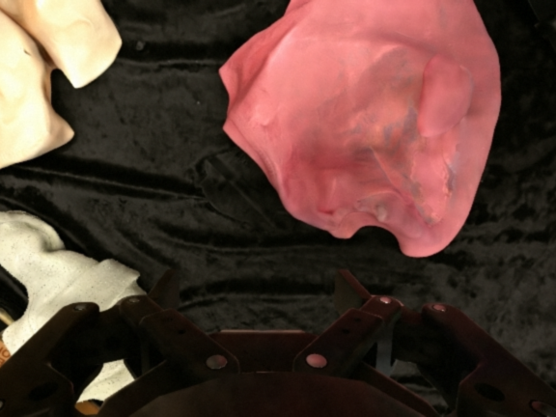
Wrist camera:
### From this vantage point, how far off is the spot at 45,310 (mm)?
248

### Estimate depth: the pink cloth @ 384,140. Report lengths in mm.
278

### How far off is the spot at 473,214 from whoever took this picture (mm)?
324

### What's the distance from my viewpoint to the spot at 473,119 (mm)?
248

